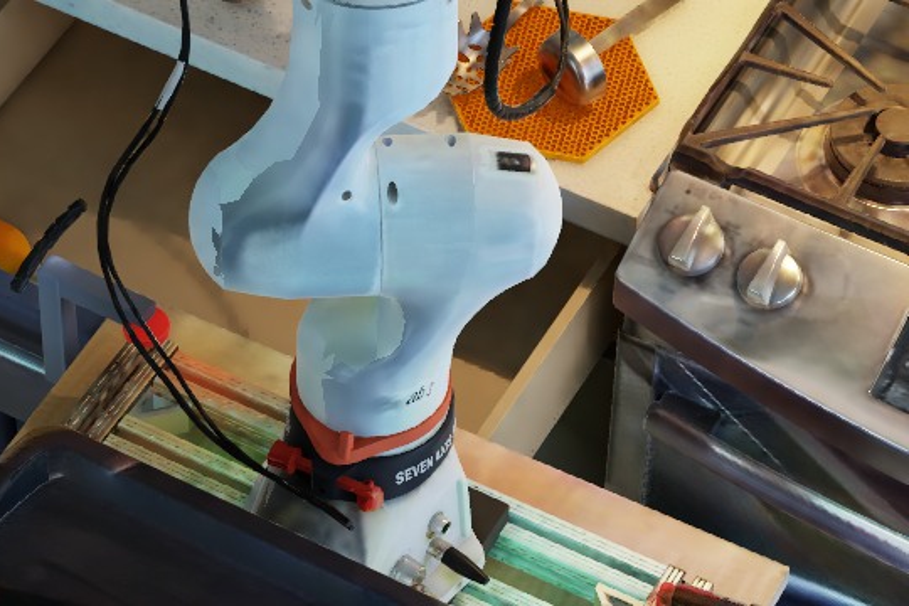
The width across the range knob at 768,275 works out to 0.05 m.
